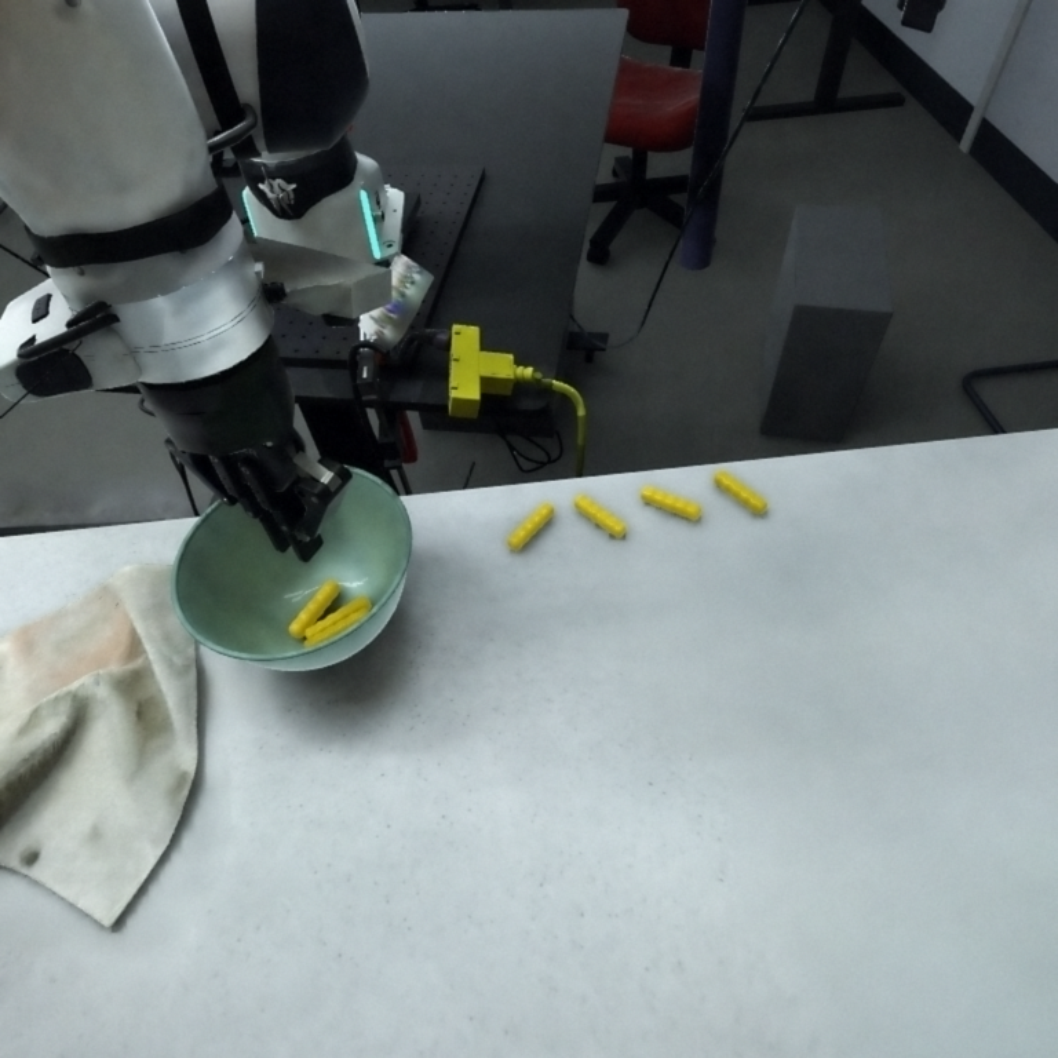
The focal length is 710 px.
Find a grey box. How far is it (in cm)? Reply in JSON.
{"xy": [832, 263], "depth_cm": 160.1}
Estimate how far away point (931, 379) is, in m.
1.921
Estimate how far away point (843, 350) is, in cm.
158.3
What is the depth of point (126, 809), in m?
0.473
